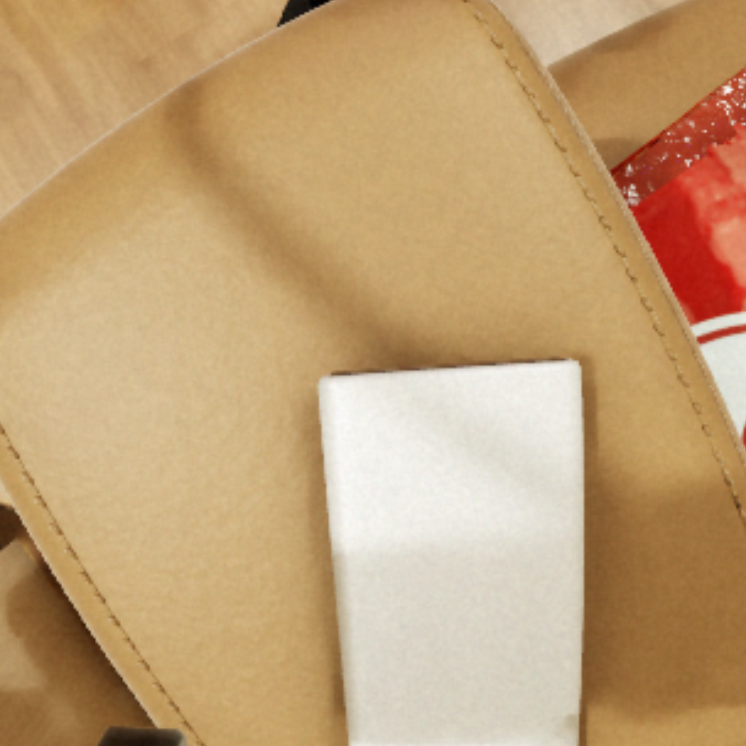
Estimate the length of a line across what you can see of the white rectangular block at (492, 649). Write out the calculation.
Real span ≈ 3.2 cm
Endpoints: (341, 660), (581, 644)
Apparent span = sqrt((581 - 341)^2 + (660 - 644)^2) = 241 px
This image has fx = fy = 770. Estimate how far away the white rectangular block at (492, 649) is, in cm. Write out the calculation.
Depth = focal length * real span / apparent span = 770 * 3.2 / 241 = 10.2 cm
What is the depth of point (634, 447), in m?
0.101
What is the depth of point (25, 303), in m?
0.099
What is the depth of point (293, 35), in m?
0.099
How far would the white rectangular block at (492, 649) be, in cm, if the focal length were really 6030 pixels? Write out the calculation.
Depth = focal length * real span / apparent span = 6030 * 3.2 / 241 = 80.1 cm
